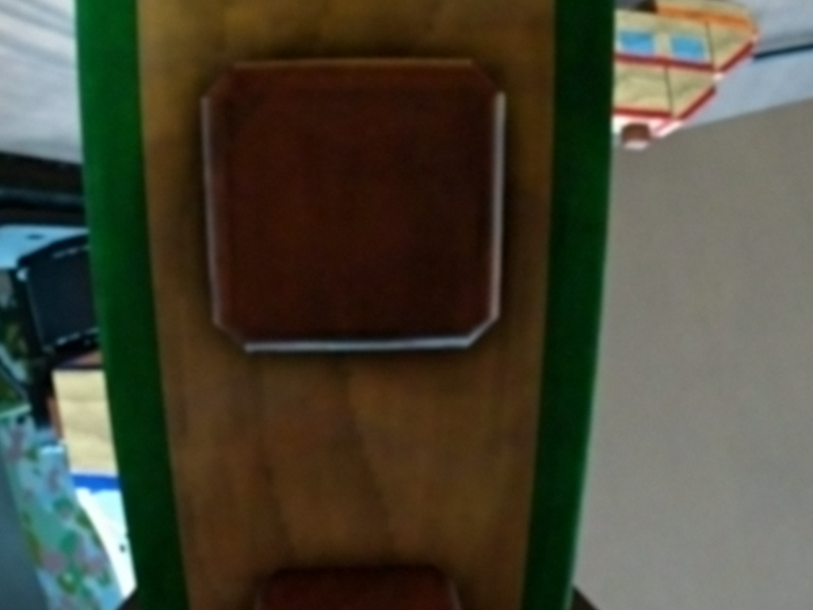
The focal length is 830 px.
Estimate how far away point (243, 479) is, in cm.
5.3
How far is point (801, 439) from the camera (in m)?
0.852
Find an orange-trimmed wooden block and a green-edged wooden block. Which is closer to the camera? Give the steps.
Orange-trimmed wooden block: pixel (729, 16), depth ≈ 40.5 cm
Green-edged wooden block: pixel (328, 246), depth ≈ 3.6 cm
Compare the depths: 3.6 < 40.5
Closer to the camera: green-edged wooden block
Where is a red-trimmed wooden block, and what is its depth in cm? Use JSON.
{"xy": [690, 91], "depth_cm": 40.3}
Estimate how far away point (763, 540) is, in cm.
88.5
